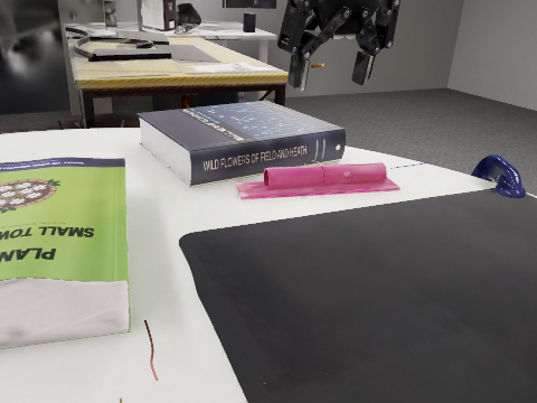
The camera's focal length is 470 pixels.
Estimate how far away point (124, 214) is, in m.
0.408
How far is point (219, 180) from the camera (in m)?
0.593
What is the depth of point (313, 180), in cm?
56.4
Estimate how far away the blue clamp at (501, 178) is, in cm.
56.7
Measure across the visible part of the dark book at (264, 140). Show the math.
Real size ≈ 28.4 cm
Opposite edges: (147, 152), (345, 132)
Apparent size = sqrt((345 - 147)^2 + (152 - 132)^2) = 199 px
